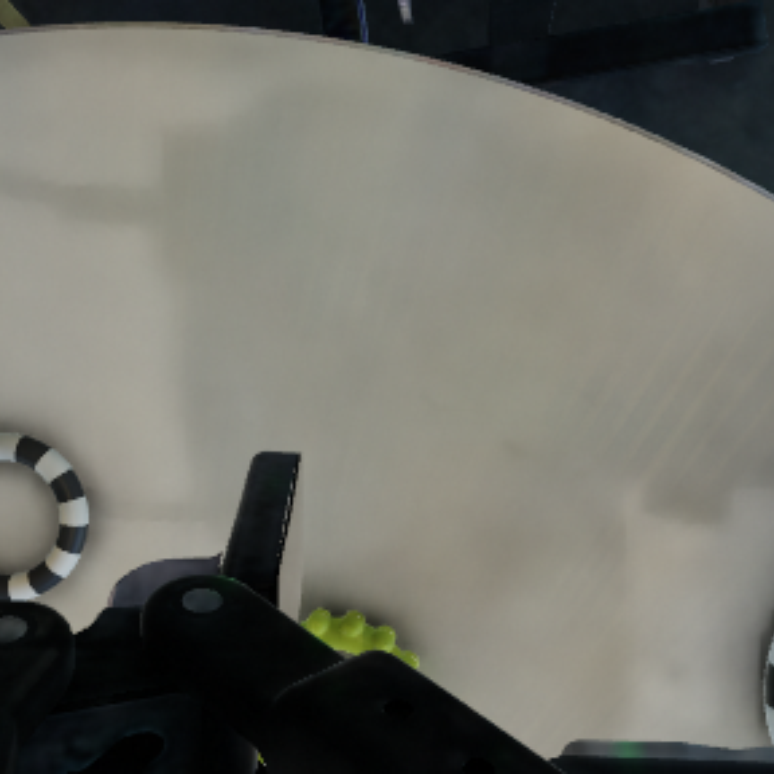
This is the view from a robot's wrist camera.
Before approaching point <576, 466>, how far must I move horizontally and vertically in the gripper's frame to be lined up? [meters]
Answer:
The alignment correction needed for point <576, 466> in gripper coordinates is 0.034 meters right and 0.089 meters down.
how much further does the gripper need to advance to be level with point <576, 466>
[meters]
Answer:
Estimated 0.199 meters.
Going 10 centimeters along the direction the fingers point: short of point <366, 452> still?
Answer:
yes
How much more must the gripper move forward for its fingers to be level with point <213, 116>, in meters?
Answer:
Estimated 0.249 meters.
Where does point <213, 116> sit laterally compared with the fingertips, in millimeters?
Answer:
I'd say 93 millimeters left.
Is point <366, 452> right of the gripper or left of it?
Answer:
Going by the photo, left.
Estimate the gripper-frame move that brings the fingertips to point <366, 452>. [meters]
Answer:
The gripper should go 0.039 meters left, 0.088 meters down and 0.207 meters forward.
